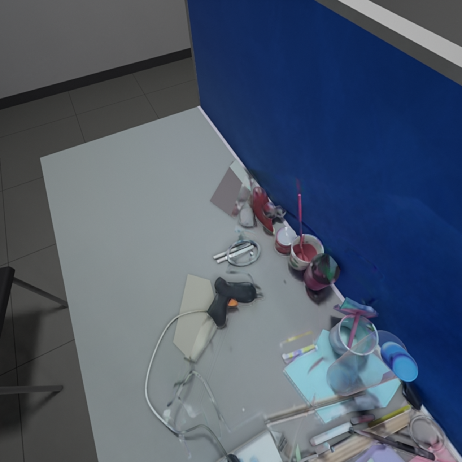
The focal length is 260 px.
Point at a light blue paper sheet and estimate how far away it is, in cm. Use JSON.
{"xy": [309, 371], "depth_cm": 52.7}
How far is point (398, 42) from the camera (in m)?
0.28
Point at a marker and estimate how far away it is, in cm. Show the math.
Pixel: (334, 432)
Edges: (309, 441), (352, 426)
Size in pixels = sqrt((352 - 309)**2 + (441 - 426)**2) = 46 px
Real size ~ 8.3 cm
Depth = focal length * real size / size in pixels = 260 * 8.3 / 46 = 46.9 cm
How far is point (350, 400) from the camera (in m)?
0.50
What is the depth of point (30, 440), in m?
1.06
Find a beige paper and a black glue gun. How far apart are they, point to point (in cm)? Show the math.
Beige paper: pixel (191, 344), depth ~ 55.6 cm
Black glue gun: pixel (222, 297), depth ~ 59.2 cm
Difference in the image plane ~ 11.3 cm
Depth difference = 59.2 - 55.6 = 3.6 cm
Straight-line distance = sqrt(difference in the image plane**2 + depth difference**2) = sqrt(11.3**2 + 3.6**2) = 11.9 cm
